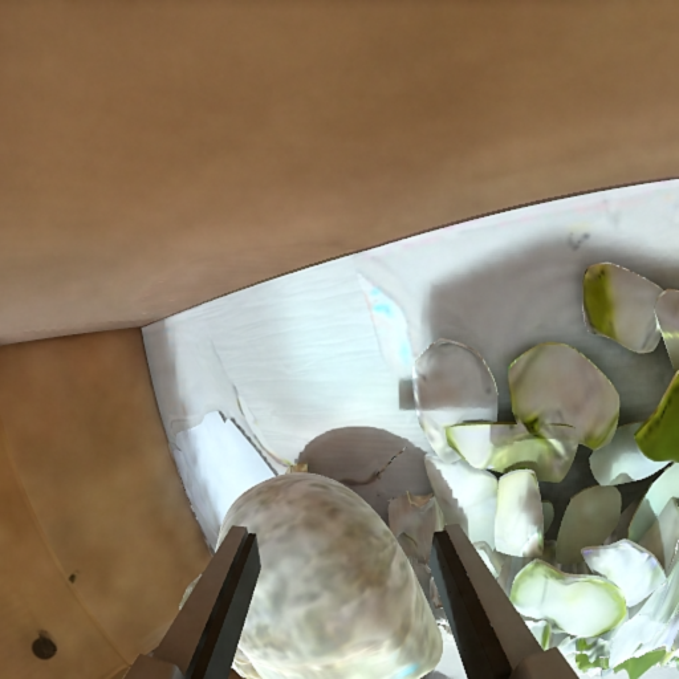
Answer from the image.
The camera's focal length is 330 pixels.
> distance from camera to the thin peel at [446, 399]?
13.7 centimetres
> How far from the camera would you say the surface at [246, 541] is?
6.8 centimetres
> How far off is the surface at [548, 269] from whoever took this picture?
11.1 centimetres
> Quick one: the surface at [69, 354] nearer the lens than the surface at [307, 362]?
Nope
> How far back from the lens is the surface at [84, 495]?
19.6 centimetres
